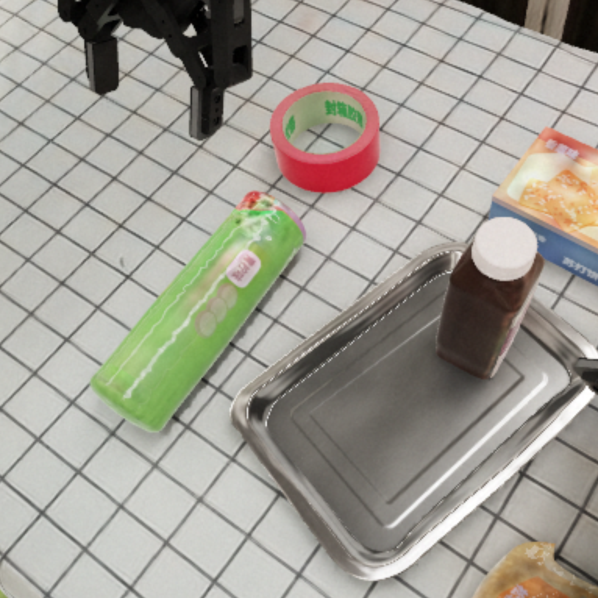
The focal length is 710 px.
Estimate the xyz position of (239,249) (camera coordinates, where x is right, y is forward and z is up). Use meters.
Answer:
(-0.047, 0.578, 0.040)

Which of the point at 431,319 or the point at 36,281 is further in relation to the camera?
the point at 36,281

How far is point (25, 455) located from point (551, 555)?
41.0 cm

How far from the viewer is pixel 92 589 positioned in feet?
1.73

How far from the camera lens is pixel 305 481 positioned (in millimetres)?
536

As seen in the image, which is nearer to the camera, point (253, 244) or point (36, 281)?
point (253, 244)

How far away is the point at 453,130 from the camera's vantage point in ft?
2.29

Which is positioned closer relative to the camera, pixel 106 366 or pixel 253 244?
pixel 106 366

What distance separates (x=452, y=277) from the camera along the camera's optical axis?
0.47 m

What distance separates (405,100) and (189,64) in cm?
32.9

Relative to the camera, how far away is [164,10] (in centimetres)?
43.9

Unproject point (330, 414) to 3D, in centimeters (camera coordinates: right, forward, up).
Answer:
(2.5, 56.2, -9.1)

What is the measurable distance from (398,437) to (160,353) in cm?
19.2

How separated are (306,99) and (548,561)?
458 mm

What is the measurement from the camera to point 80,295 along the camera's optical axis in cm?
65.6

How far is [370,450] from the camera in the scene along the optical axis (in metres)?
0.54

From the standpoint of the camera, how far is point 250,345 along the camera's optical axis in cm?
60.8
